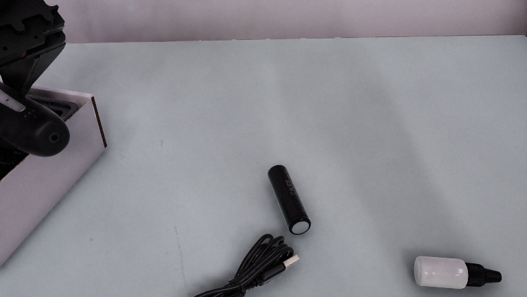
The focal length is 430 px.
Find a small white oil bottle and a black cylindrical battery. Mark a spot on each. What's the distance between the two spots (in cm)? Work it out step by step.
Small white oil bottle: at (447, 277), depth ≈ 29.4 cm
Black cylindrical battery: at (285, 182), depth ≈ 36.4 cm
Offset across the image ≈ 12.2 cm
Depth offset = 36.4 − 29.4 = 7.0 cm
Distance = √(offset across the image² + depth offset²) = √(12.2² + 7.0²) = 14.1 cm
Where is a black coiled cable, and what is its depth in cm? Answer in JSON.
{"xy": [261, 272], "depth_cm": 29.5}
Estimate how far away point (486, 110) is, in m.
0.480
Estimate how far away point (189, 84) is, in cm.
52.6
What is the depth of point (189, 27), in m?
0.644
